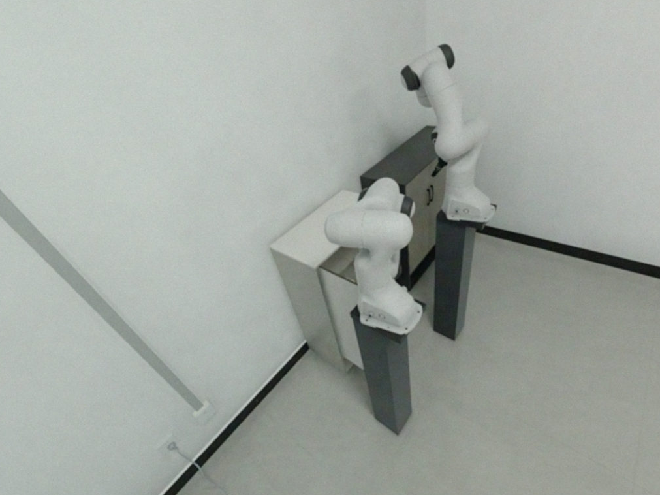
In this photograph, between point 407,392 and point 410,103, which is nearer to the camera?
point 407,392

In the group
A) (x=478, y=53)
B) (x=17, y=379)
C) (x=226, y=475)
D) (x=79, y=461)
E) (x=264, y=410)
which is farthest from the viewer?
(x=478, y=53)

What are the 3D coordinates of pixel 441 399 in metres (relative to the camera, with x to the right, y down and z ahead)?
(0.599, 0.817, 1.680)

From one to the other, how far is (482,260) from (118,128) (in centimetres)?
237.9

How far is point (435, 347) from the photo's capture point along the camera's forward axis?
192.1 cm

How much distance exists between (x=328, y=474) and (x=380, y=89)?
6.880 feet

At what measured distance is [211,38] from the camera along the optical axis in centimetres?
108.4

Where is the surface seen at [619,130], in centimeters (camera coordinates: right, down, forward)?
(159.3, -64.2, 171.8)

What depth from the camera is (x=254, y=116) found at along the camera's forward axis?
1.295 m

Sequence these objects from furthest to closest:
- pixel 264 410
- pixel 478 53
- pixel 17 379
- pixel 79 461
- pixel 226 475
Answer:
pixel 478 53 > pixel 264 410 > pixel 226 475 > pixel 79 461 > pixel 17 379

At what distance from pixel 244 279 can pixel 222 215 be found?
13.73 inches

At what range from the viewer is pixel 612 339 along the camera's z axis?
1758 mm

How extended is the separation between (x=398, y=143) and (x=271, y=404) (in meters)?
1.883

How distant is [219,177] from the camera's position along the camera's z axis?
1.257m

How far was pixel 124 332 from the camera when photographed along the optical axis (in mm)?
1138

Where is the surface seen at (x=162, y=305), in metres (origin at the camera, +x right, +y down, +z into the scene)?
(-0.664, 0.228, 1.232)

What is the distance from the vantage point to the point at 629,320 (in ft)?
5.972

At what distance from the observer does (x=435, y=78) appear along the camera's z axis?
1166mm

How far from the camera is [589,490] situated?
1297mm

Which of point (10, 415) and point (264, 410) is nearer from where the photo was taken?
point (10, 415)

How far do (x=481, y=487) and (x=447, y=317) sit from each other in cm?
79.4

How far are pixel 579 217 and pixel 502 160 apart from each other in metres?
0.622
